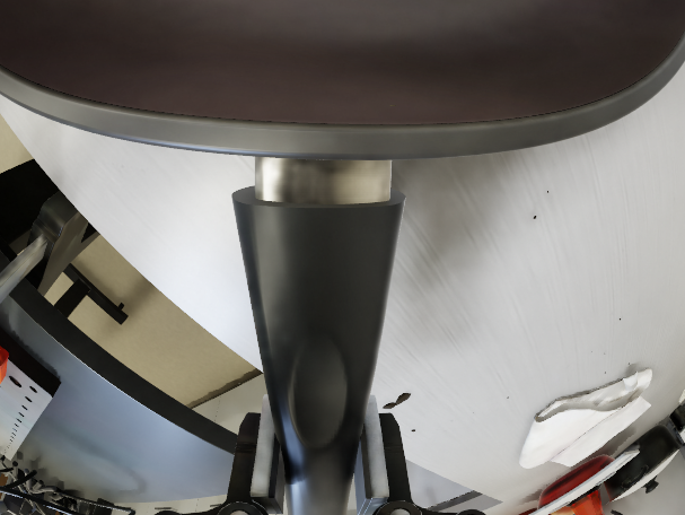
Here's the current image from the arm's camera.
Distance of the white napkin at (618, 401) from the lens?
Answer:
10.7 in
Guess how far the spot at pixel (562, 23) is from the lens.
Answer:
3.0 in
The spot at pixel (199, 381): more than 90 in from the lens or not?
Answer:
no
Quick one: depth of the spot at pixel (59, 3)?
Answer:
2.1 in
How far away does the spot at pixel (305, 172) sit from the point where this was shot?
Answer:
2.7 in
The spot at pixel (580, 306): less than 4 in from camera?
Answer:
no
